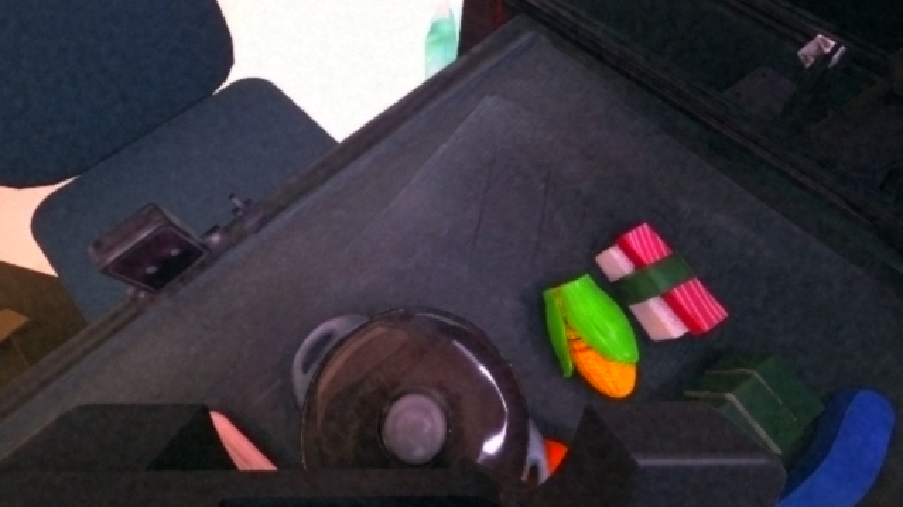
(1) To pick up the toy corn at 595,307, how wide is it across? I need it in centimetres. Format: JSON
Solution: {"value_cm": 3.0}
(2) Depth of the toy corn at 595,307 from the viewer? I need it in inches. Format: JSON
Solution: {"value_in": 8.1}
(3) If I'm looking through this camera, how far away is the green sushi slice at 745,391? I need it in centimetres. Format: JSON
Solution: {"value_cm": 19.4}
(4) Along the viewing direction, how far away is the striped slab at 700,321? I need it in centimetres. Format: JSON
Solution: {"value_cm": 21.2}
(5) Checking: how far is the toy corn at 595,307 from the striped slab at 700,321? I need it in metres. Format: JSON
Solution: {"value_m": 0.071}
